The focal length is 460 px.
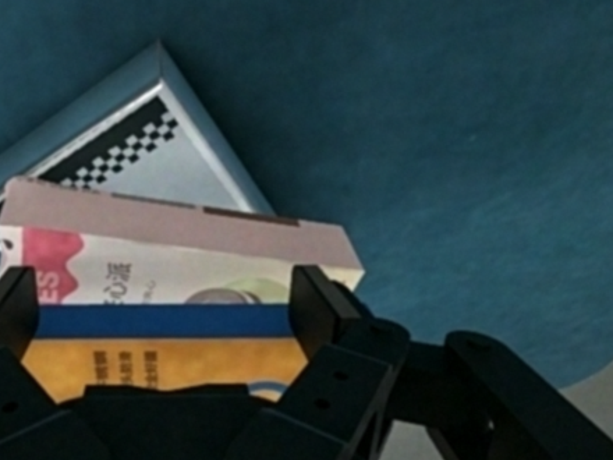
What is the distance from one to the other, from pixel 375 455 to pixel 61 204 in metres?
0.15

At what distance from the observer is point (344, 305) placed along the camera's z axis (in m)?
0.12

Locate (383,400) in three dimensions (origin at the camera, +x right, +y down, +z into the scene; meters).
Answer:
(0.012, 0.032, 0.093)

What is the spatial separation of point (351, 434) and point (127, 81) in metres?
0.18

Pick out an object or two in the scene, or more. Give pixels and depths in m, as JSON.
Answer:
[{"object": "white box", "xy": [134, 140], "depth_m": 0.187}]

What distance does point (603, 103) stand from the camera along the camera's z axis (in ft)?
1.03

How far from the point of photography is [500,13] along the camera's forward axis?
0.851 feet

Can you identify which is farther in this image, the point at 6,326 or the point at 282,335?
the point at 282,335

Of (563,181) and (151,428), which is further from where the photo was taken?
(563,181)

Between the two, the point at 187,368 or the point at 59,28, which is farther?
the point at 59,28

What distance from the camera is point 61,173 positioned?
185mm

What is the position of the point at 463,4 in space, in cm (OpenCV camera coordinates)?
(6.6, -10.5, 25.0)

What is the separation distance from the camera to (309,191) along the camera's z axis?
0.976ft

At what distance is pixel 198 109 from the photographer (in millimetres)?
220

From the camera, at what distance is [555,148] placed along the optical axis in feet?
1.08

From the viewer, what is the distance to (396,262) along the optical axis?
36.1 cm

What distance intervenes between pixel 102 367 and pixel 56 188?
0.298ft

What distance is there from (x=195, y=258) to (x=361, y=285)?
0.20m
